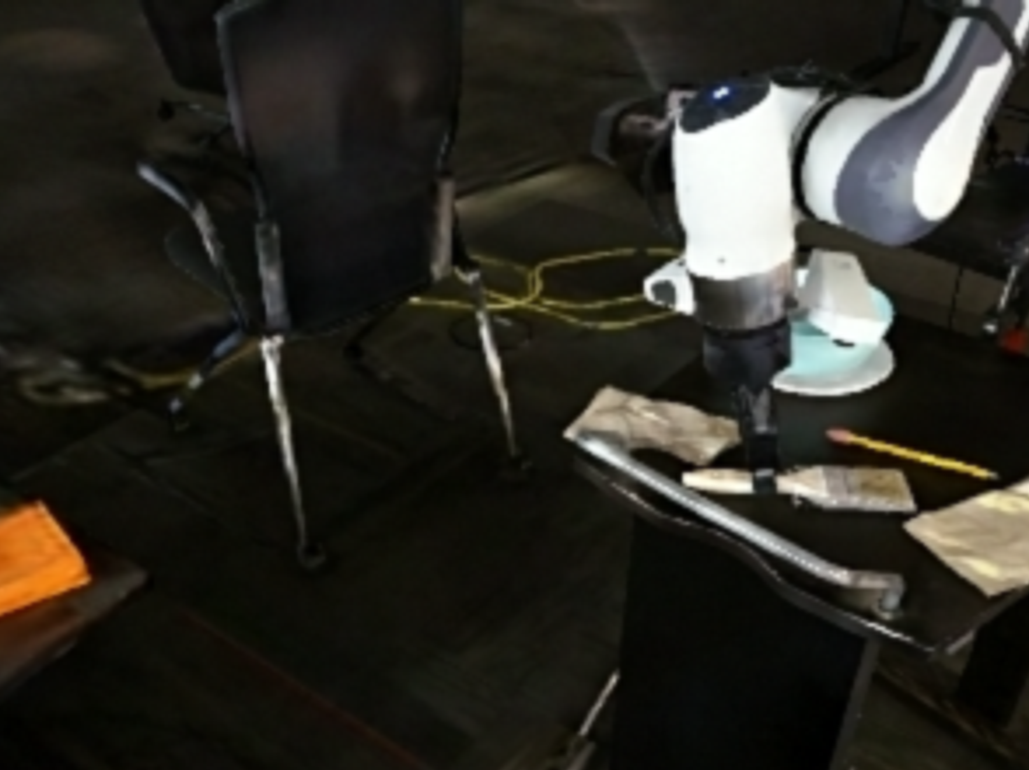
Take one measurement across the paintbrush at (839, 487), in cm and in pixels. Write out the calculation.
Real size: about 11.9 cm
Edges: (777, 484), (909, 491)
Size in pixels = sqrt((909 - 777)^2 + (491 - 484)^2) = 132 px
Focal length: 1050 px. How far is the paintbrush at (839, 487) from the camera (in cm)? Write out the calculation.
Distance = focal length * real size / size in pixels = 1050 * 11.9 / 132 = 94.7 cm
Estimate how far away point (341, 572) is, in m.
1.974
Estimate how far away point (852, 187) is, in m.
0.768
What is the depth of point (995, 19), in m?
0.746
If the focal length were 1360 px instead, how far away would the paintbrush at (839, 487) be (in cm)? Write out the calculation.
Distance = focal length * real size / size in pixels = 1360 * 11.9 / 132 = 122.6 cm
